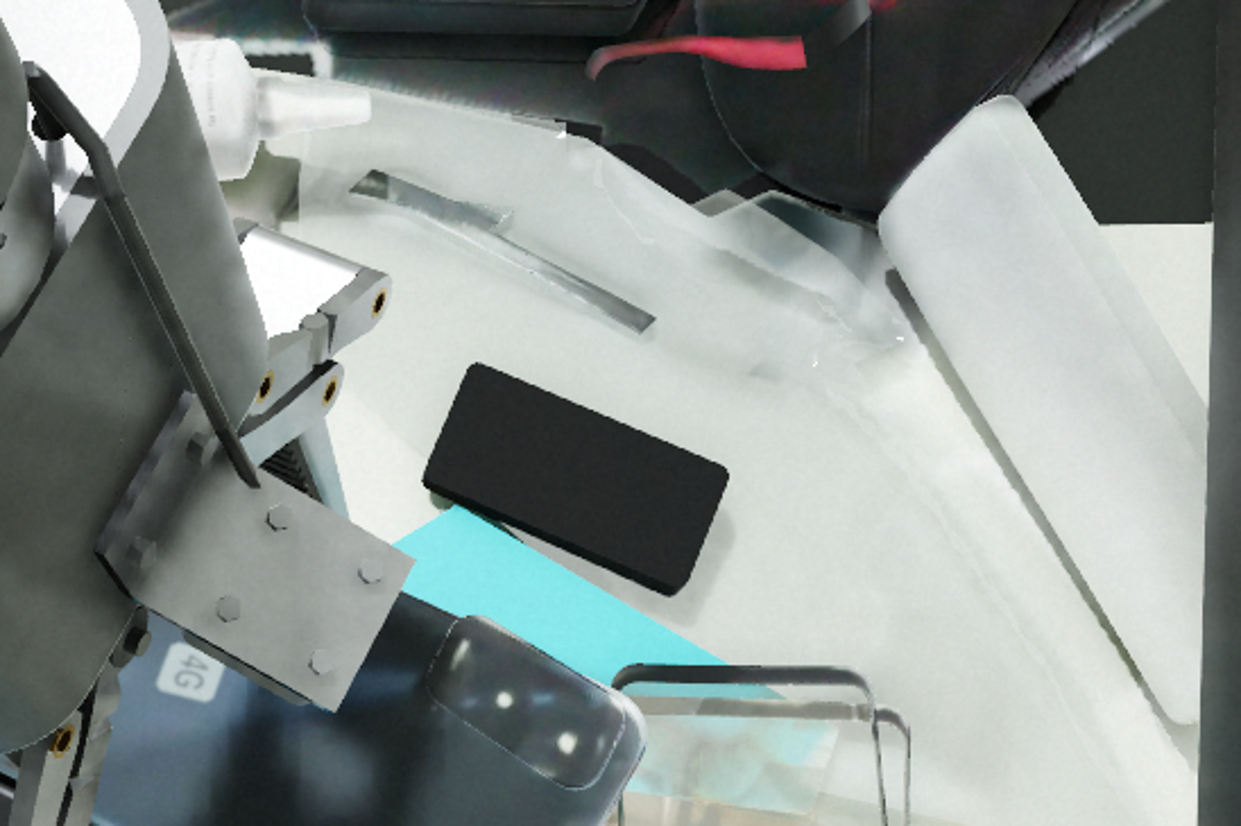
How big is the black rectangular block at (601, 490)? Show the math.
Physical span ≈ 7.2 cm
Edges: (444, 423), (706, 535)
Apparent span = sqrt((706 - 444)^2 + (535 - 423)^2) = 285 px
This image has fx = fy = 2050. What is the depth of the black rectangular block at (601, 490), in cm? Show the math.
Distance = focal length * physical span / apparent span = 2050 * 7.2 / 285 = 51.8 cm
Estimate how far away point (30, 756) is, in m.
0.317
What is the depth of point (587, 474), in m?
0.517
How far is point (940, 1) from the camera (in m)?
0.538
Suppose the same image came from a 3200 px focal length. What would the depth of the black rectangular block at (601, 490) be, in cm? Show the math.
Distance = focal length * physical span / apparent span = 3200 * 7.2 / 285 = 80.8 cm
